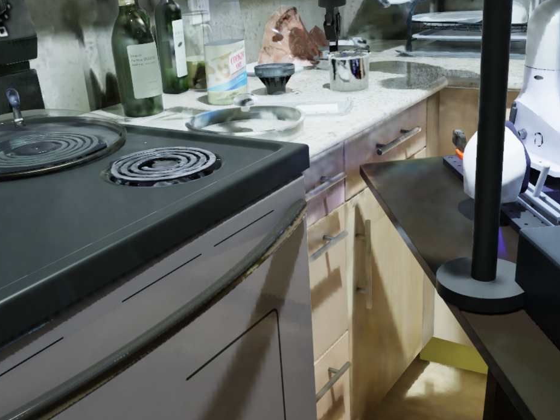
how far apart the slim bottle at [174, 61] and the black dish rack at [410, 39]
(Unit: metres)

0.77 m

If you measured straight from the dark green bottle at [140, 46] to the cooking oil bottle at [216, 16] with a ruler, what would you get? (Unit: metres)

0.17 m

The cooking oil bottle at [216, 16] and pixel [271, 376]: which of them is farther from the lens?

The cooking oil bottle at [216, 16]

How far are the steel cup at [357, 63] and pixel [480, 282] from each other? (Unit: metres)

0.84 m

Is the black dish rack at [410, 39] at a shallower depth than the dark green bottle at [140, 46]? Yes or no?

No

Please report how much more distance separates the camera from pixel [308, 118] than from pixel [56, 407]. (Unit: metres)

0.76 m

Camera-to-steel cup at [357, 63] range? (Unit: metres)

1.51 m

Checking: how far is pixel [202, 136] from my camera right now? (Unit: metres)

1.05 m

